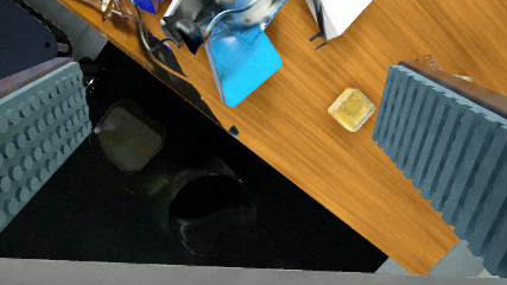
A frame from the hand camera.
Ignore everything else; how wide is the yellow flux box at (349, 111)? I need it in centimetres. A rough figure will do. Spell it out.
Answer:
Six centimetres.
